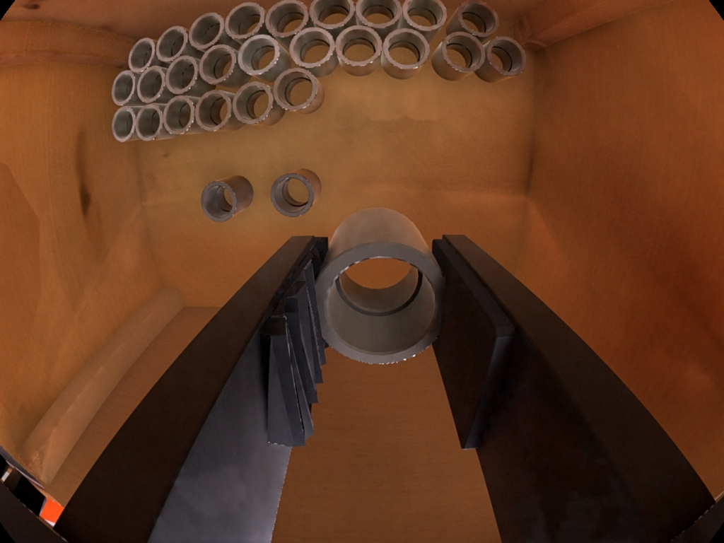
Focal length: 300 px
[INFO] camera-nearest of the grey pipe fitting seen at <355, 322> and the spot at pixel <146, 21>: The grey pipe fitting seen at <355, 322>.
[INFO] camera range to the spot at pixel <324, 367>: 0.215 meters.
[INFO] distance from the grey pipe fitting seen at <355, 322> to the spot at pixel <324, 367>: 0.146 meters.
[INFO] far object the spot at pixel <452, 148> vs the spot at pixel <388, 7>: The spot at pixel <452, 148>.
